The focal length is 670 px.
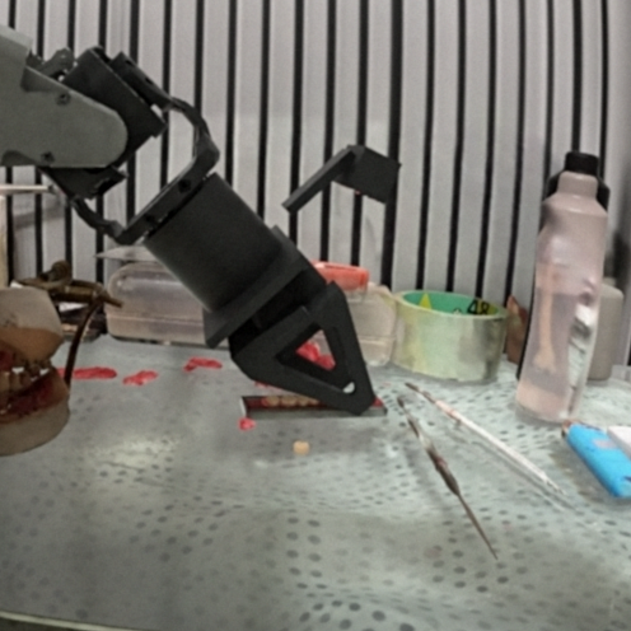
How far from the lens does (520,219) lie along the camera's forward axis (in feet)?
1.816

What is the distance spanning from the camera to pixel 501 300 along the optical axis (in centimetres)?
56.6

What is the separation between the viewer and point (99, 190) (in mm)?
351

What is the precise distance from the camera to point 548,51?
527 millimetres

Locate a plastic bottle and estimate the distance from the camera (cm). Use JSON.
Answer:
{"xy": [554, 378], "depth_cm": 41.0}

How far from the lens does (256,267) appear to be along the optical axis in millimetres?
348

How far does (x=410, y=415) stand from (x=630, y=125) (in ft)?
1.165

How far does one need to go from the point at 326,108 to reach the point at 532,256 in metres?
0.211

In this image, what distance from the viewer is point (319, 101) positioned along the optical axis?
0.525 m

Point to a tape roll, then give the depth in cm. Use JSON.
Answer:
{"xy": [426, 321], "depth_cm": 47.5}

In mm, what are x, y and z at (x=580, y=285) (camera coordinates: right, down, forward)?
(164, -21, 395)

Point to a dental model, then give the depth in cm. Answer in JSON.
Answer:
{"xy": [19, 410], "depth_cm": 29.8}

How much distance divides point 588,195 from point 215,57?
0.302m

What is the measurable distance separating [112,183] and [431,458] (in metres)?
0.224

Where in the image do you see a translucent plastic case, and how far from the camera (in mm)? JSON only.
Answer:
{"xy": [158, 328], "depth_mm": 480}

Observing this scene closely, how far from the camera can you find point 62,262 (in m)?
0.368

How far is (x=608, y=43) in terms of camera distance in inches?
20.79

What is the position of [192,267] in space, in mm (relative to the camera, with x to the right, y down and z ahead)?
(-63, -25, 344)
